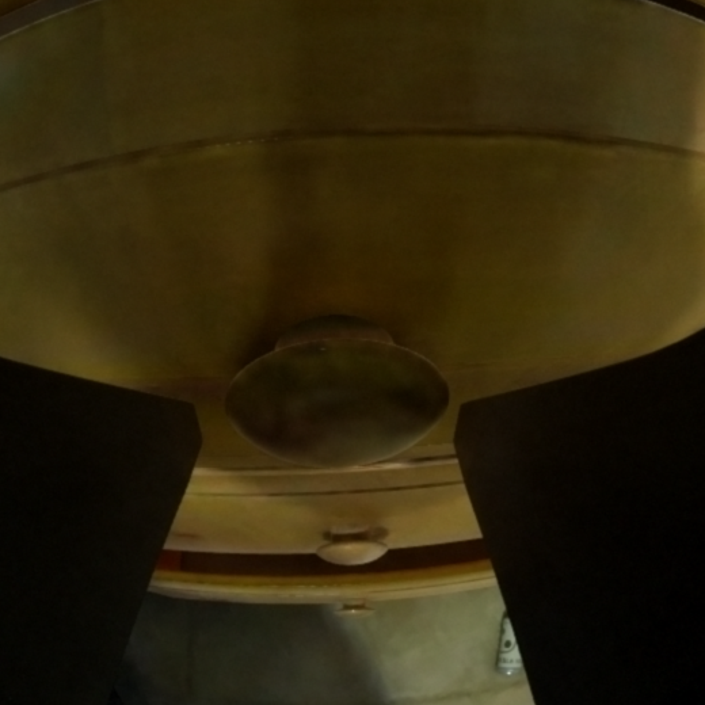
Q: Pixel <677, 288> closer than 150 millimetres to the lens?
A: Yes.
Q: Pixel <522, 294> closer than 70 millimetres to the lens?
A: No.
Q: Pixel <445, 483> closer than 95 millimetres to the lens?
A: No.
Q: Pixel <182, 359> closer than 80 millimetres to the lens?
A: No.
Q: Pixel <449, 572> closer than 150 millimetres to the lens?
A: No.
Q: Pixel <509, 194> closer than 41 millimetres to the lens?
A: No.
